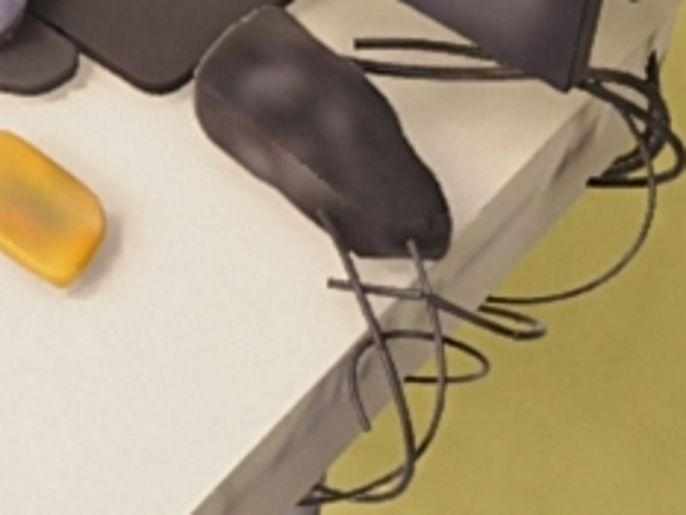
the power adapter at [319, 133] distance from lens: 82.4 cm
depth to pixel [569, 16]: 78.6 cm
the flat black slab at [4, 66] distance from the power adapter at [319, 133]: 13.0 cm
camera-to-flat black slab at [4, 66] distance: 86.5 cm
